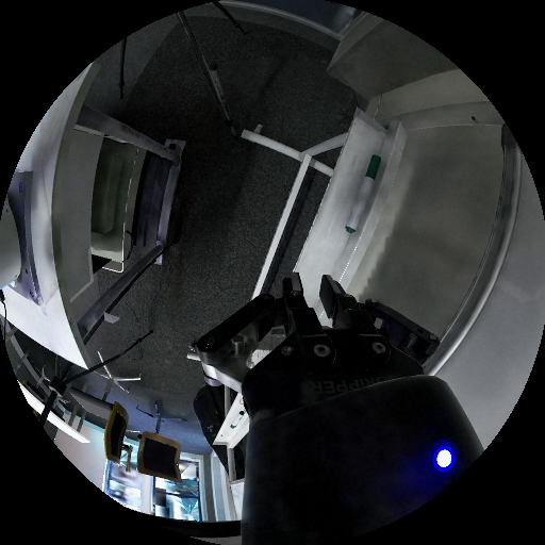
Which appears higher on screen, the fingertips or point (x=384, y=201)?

point (x=384, y=201)

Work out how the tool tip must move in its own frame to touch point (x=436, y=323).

right by 36 cm, down by 16 cm, forward by 11 cm

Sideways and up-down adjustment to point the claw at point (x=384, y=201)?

right by 14 cm, up by 8 cm

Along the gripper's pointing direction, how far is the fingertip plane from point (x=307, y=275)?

13 cm

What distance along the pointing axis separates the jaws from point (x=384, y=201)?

13 cm

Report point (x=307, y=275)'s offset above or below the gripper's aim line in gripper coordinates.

down by 5 cm

